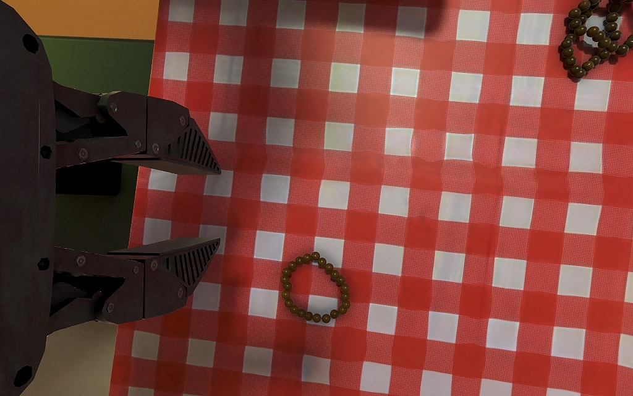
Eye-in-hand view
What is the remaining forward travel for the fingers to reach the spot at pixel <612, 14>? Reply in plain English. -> The fingertips would draw level with the spot at pixel <612, 14> after a forward move of 7.6 cm.
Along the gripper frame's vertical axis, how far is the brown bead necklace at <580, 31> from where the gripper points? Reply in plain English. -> For the arm to point straight at the brown bead necklace at <580, 31>, its up/down shift in gripper coordinates is 14.0 cm up.
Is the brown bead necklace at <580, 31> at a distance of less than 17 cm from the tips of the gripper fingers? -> nope
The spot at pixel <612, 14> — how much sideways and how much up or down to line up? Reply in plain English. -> To point right at the spot at pixel <612, 14>, I need to shift 30.6 cm to the right and 15.3 cm up.
